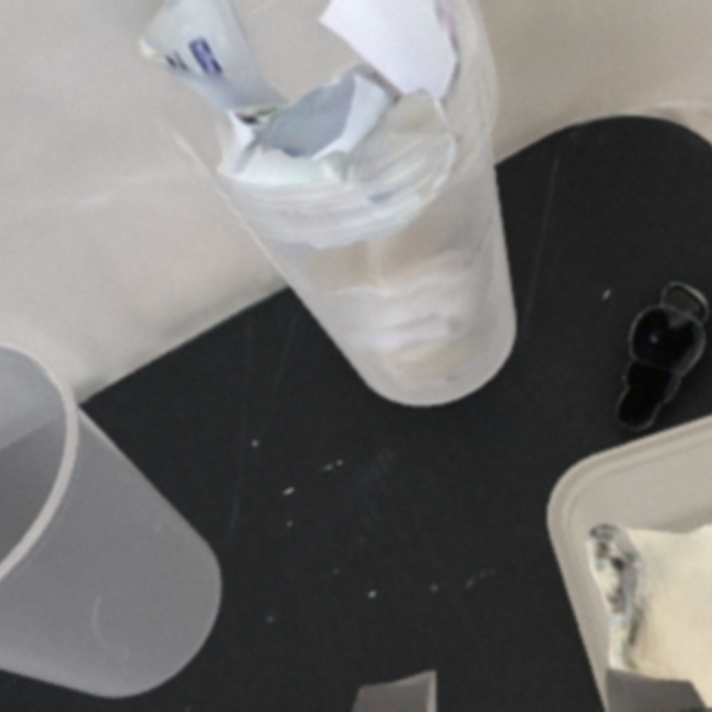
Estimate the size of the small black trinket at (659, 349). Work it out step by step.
True size ≈ 5.1 cm
Opposite edges: (616, 414), (698, 291)
Size in the image = √((698 − 616)² + (414 − 291)²) = 148 px
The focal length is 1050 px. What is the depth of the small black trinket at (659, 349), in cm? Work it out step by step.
Depth = focal length × true size / size in the image = 1050 × 5.1 / 148 = 36.2 cm
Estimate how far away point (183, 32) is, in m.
0.29
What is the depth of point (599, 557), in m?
0.32
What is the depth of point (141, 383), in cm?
41.1
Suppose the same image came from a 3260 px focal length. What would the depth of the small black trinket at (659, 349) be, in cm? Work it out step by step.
Depth = focal length × true size / size in the image = 3260 × 5.1 / 148 = 112.3 cm
